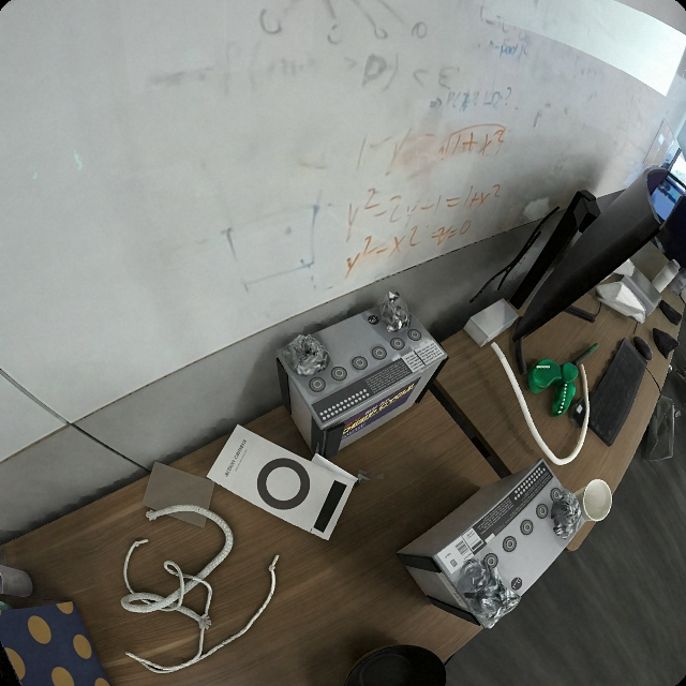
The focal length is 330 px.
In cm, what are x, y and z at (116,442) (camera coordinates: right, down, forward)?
(-38.2, 16.7, 44.7)

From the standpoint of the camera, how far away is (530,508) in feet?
1.214

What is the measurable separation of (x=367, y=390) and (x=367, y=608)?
395 millimetres

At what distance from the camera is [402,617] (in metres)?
0.433

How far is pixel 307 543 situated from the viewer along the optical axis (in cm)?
50.3

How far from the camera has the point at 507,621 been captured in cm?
82.9

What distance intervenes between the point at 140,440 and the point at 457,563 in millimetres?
532

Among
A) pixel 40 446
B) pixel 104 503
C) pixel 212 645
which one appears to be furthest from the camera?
pixel 104 503

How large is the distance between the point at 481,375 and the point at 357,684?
2.310ft

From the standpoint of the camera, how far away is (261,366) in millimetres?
544

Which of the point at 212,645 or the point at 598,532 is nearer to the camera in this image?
the point at 212,645

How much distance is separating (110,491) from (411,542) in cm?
63.9

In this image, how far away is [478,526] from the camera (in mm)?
356

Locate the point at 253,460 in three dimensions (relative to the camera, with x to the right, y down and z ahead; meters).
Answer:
(-0.153, 0.200, 0.524)

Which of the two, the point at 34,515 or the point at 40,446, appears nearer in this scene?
the point at 40,446

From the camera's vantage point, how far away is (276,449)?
539 millimetres

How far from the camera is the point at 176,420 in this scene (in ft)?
1.679
